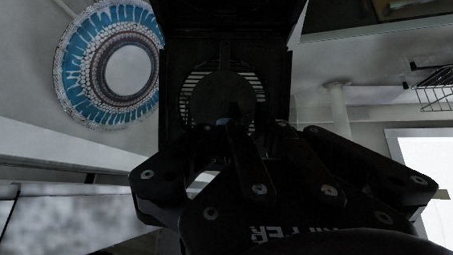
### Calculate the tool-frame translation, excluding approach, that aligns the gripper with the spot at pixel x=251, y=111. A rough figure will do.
1 inch right / 1 inch down

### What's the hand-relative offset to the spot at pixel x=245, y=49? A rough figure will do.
1 inch right / 2 inches up / 4 inches forward

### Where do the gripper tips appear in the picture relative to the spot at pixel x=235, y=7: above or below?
below

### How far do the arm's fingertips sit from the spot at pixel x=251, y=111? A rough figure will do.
2 inches

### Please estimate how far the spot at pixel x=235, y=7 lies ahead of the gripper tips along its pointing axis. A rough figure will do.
4 inches

